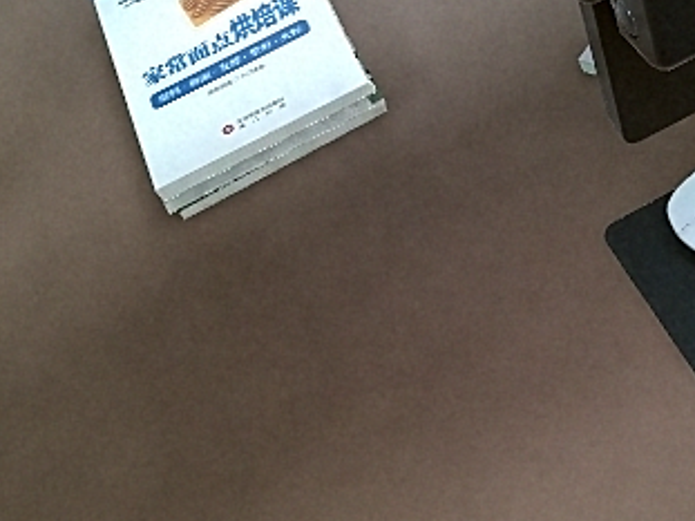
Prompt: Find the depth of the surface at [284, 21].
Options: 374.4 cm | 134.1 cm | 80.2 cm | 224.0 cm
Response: 80.2 cm

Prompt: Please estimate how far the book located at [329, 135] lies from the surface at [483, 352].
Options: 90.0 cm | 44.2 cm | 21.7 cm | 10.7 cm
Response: 21.7 cm

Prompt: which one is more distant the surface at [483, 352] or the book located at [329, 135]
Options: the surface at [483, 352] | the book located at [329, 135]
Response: the book located at [329, 135]

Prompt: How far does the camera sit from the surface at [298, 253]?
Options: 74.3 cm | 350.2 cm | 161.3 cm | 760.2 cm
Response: 74.3 cm

